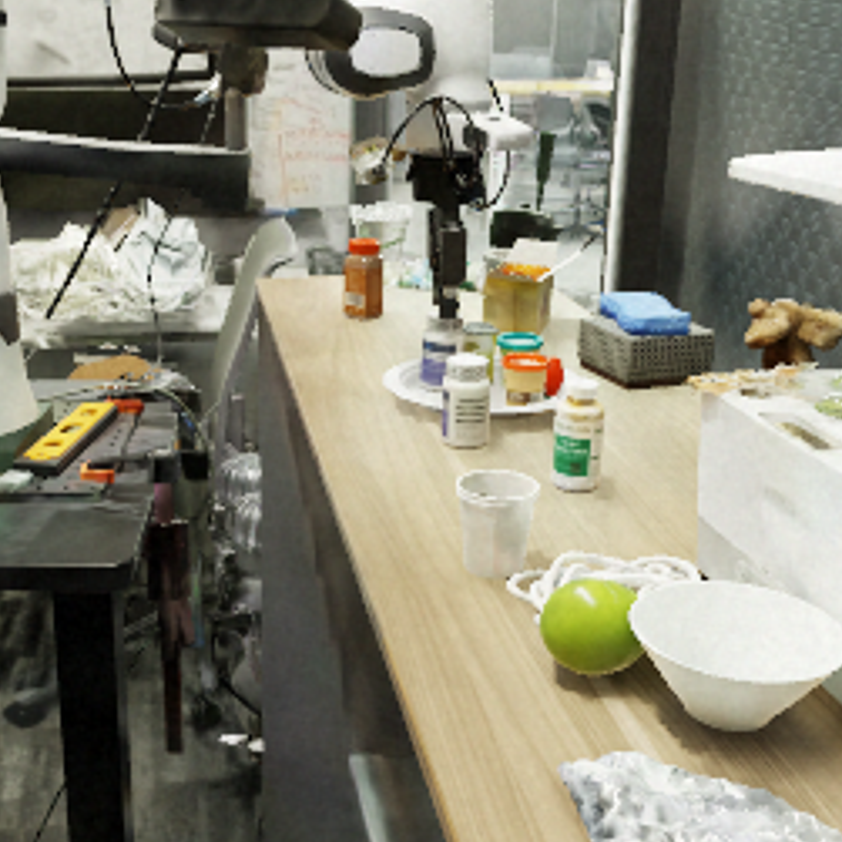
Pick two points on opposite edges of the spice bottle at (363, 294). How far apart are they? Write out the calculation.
Physical size ≈ 8.9 cm
Edges: (363, 254), (363, 321)
Size in the image = 321 − 254 = 67 px
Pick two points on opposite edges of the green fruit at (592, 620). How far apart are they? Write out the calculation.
Physical size ≈ 5.9 cm
Edges: (592, 576), (592, 674)
Size in the image = 674 − 576 = 98 px
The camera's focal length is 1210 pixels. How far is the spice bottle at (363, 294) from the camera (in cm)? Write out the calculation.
Distance from the camera = focal length × physical size ÷ size in the image = 1210 × 8.9 ÷ 67 = 160.7 cm
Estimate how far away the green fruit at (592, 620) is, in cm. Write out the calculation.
Distance from the camera = focal length × physical size ÷ size in the image = 1210 × 5.9 ÷ 98 = 72.8 cm
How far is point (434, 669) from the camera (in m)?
0.766
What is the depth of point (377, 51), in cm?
116.8
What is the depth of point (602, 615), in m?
0.724
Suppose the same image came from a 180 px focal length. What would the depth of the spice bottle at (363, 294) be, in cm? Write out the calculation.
Distance from the camera = focal length × physical size ÷ size in the image = 180 × 8.9 ÷ 67 = 23.9 cm
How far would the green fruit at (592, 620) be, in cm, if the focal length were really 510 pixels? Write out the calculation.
Distance from the camera = focal length × physical size ÷ size in the image = 510 × 5.9 ÷ 98 = 30.7 cm
